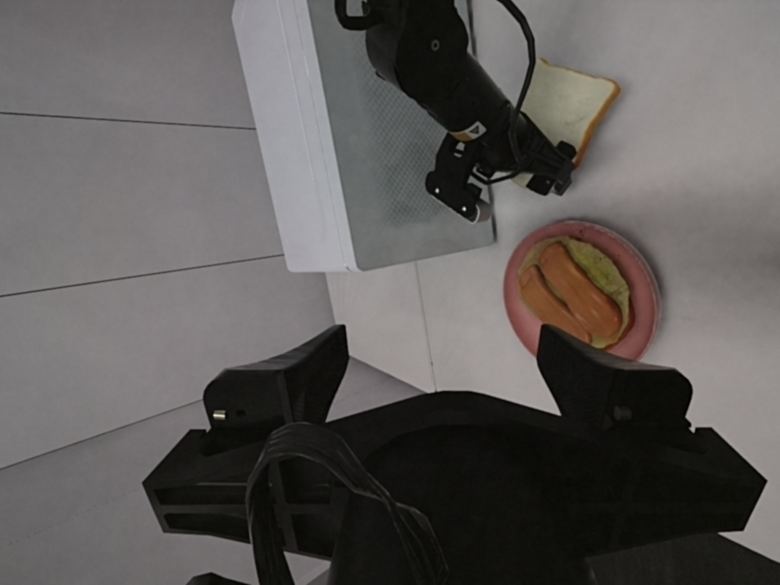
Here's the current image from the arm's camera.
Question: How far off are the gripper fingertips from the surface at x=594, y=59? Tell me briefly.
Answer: About 393 millimetres from the surface at x=594, y=59.

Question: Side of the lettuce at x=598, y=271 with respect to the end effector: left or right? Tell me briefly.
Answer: Right, that's it.

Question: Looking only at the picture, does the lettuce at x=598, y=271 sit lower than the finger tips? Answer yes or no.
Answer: No.

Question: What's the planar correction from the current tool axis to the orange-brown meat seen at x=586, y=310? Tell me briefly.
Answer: Go 185 millimetres to the right and 78 millimetres down.

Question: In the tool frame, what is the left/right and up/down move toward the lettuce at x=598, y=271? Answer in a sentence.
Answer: The gripper should go 193 millimetres to the right and 29 millimetres down.

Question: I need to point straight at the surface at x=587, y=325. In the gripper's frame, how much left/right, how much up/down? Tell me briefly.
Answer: Shift 189 millimetres to the right and 98 millimetres down.

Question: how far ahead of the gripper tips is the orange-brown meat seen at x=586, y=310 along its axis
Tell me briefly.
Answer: The orange-brown meat seen at x=586, y=310 is 219 millimetres ahead.

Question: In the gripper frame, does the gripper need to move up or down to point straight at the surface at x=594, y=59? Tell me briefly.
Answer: Go up.

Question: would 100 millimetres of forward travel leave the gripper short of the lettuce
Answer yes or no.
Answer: yes

